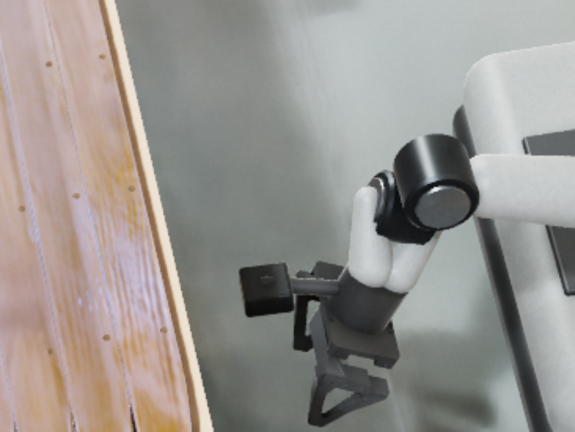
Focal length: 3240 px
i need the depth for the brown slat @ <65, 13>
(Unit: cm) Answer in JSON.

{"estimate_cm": 242}

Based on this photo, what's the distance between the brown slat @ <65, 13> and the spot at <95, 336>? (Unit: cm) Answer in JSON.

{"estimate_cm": 30}

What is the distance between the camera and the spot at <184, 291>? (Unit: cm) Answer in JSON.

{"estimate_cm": 337}

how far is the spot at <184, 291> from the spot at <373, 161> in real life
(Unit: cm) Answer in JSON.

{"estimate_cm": 26}

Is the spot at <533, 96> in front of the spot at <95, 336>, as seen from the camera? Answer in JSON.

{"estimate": false}

